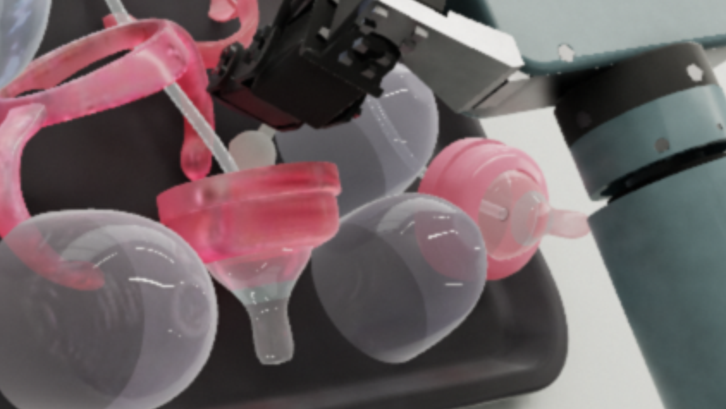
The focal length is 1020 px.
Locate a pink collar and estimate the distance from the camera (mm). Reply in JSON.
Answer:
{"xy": [253, 234], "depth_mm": 306}

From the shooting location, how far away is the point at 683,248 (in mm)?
280

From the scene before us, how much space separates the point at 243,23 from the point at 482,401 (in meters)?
0.17

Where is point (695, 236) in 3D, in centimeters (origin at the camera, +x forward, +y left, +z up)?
(27.9, -8.3, -0.9)

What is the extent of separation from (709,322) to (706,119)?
0.177ft

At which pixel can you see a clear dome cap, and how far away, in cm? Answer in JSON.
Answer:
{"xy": [62, 315], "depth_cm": 24.2}

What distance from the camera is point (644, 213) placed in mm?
285

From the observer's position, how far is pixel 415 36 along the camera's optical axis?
0.846 feet

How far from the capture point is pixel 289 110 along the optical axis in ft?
1.02

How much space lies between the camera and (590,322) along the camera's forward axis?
51.6 cm

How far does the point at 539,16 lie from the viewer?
0.932 feet

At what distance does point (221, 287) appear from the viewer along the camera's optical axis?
0.35m

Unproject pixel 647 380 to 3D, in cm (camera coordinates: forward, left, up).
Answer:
(52.6, -13.7, -8.7)

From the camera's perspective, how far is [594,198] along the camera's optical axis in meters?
0.31
